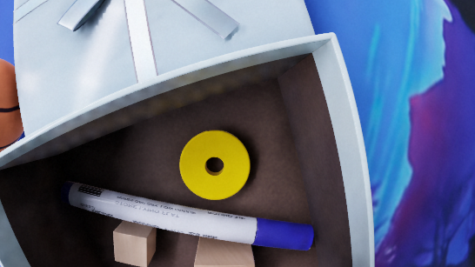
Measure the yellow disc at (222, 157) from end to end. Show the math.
True size ≈ 3.6 cm
Edge pixels: (190, 189), (240, 140)
Size in pixels = √((240 − 190)² + (189 − 140)²) = 70 px
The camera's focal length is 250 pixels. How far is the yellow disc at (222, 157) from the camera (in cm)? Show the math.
Distance from the camera = focal length × true size / size in pixels = 250 × 3.6 / 70 = 12.9 cm
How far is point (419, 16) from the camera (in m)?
0.114
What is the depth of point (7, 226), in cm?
7.9
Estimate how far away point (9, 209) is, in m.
0.083
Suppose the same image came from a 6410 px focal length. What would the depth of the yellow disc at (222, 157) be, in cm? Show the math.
Distance from the camera = focal length × true size / size in pixels = 6410 × 3.6 / 70 = 329.7 cm
